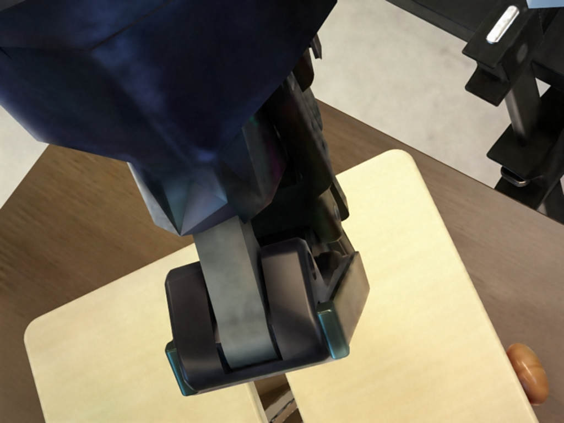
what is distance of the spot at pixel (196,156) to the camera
0.222 m
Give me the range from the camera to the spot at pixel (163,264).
0.456 m
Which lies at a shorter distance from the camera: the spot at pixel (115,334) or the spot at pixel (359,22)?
the spot at pixel (115,334)
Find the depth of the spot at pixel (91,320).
0.455 m
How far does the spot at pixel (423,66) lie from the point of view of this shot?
1.432 m
